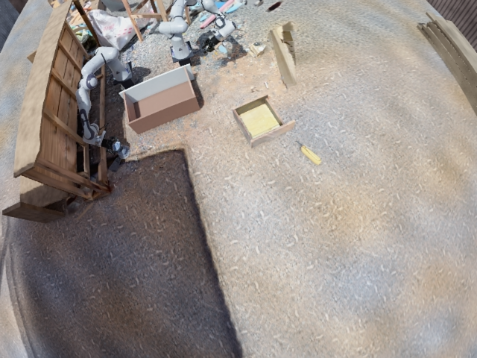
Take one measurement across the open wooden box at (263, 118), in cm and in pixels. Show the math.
True span: about 35.7 cm
Edge pixels: (254, 98), (273, 137)
Span in the image = sqrt((273 - 254)^2 + (137 - 98)^2) = 43 px
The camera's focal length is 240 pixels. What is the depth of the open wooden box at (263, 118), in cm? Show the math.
Depth = focal length * true span / span in the image = 240 * 35.7 / 43 = 199.3 cm
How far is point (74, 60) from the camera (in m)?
1.842
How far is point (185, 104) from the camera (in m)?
1.860
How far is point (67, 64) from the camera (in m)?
1.764
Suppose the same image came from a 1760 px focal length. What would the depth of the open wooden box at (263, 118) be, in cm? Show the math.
Depth = focal length * true span / span in the image = 1760 * 35.7 / 43 = 1461.2 cm
